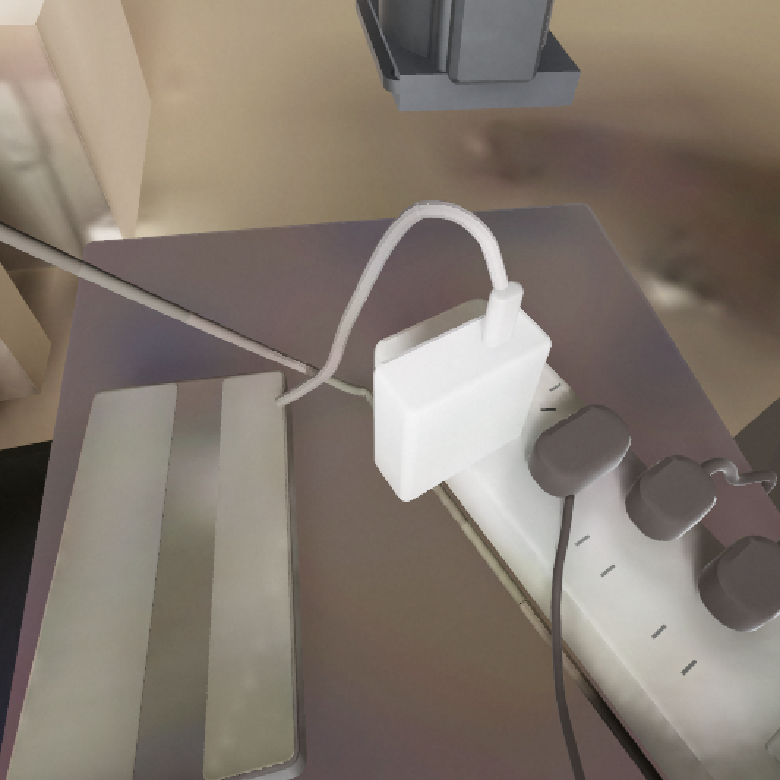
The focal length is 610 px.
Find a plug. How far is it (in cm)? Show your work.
Pixel: (660, 517)
Endpoints: (638, 528), (700, 466)
Size in pixels = √((700 − 638)² + (528 − 466)²) = 88 px
Real size ≈ 3.1 cm
Distance = focal length × real size / size in pixels = 610 × 3.1 / 88 = 21.5 cm
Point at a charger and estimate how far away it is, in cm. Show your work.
Pixel: (498, 356)
Endpoints: (374, 448), (547, 335)
Size in pixels = √((547 − 374)² + (448 − 335)²) = 207 px
Real size ≈ 6.8 cm
Distance = focal length × real size / size in pixels = 610 × 6.8 / 207 = 20.0 cm
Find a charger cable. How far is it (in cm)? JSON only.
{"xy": [470, 224], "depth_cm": 15.5}
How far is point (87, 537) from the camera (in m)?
0.197
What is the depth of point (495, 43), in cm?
17.5
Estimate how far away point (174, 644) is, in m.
0.181
